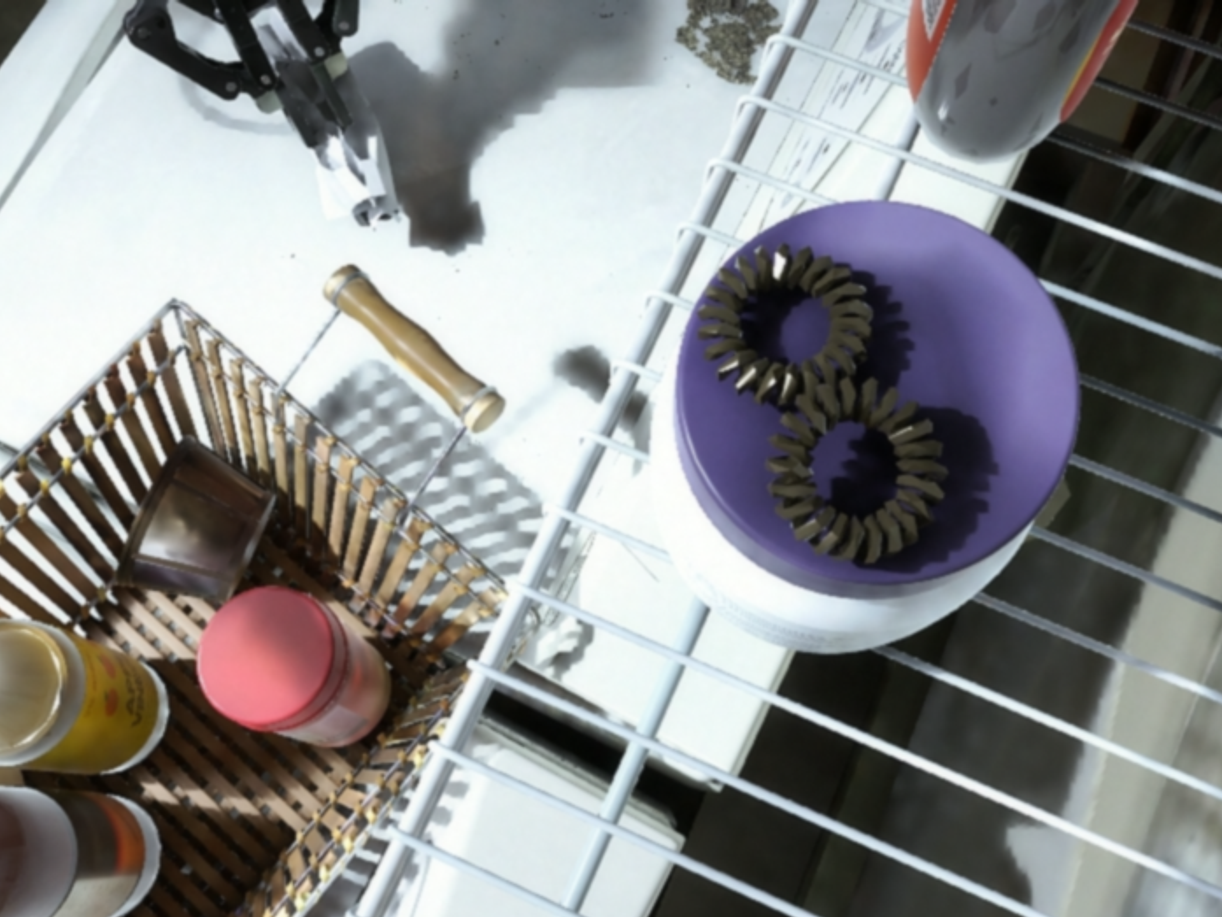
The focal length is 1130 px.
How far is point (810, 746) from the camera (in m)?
1.472
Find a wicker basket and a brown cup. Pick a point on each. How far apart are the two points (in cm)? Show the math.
Wicker basket: at (370, 312), depth ≈ 54.1 cm
Brown cup: at (207, 558), depth ≈ 57.3 cm
Difference in the image plane ≈ 15.0 cm
Depth difference = 57.3 − 54.1 = 3.2 cm
Total distance = √(difference in the image plane² + depth difference²) = √(15.0² + 3.2²) = 15.3 cm
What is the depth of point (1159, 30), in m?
0.372
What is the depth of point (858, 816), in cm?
137.8
